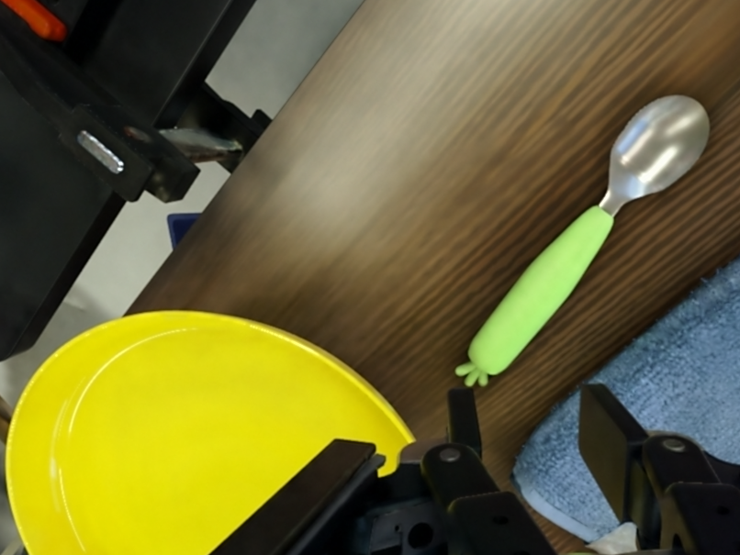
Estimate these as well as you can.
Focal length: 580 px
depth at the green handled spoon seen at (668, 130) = 23 centimeters
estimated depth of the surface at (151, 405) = 25 centimeters
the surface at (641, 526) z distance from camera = 12 centimeters
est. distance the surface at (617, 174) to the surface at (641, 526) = 16 centimeters
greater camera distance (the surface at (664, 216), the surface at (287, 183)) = The surface at (287, 183)
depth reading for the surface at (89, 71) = 26 centimeters
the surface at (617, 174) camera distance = 24 centimeters
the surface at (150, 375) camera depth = 24 centimeters
